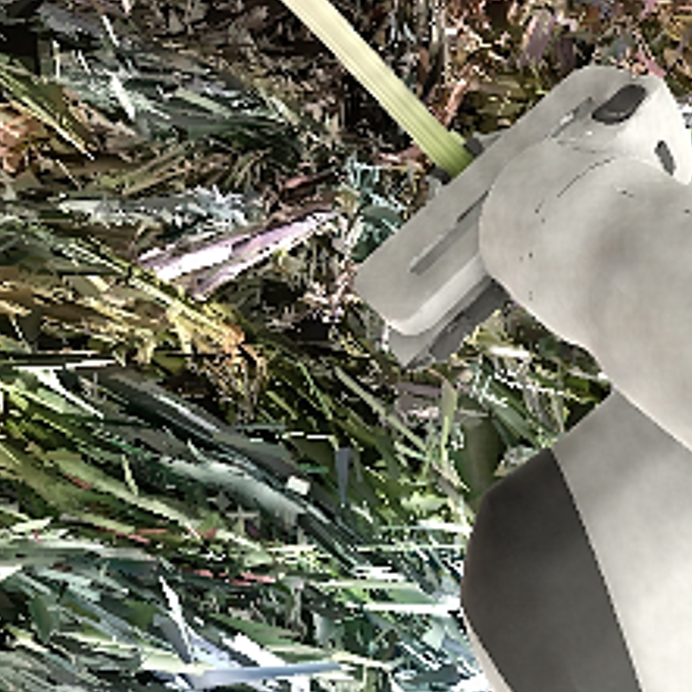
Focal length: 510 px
Q: What's the distance to the long leaf stalk at pixel column 433, row 136 from the camera position in mm?
A: Approx. 325 mm.
Q: What depth would a depth sensor at the camera report for the point at column 327, row 468 in mm?
A: Approx. 610 mm.
Q: Give the range difference of the point at column 17, row 82 relative to the point at column 659, row 92. (in mm)
A: Approx. 317 mm.
Q: Can you tell if the point at column 292, row 480 is more than 310 mm away from the camera?
A: Yes.
Q: Say whether the point at column 377, row 305 is located less than 100 mm from the camera that shot this.
A: No.
Q: how far away is the point at column 176, row 427 from the camera in this shot
(in mm)
A: Approx. 602 mm.
